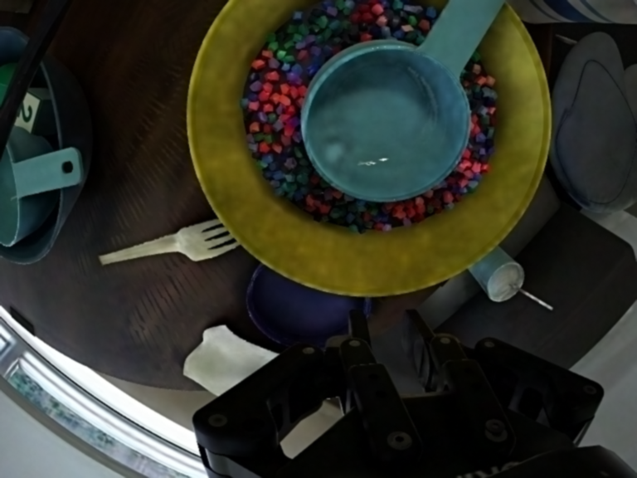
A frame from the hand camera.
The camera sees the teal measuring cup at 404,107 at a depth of 0.156 meters.
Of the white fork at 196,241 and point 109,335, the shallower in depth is the white fork at 196,241.
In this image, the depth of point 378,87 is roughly 0.149 meters.
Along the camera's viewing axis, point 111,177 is 0.201 meters out.
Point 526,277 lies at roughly 0.930 meters from the camera.
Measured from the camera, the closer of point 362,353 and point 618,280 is point 362,353.
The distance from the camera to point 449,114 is 0.147 meters.
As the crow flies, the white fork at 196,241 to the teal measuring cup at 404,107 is 0.161 meters.
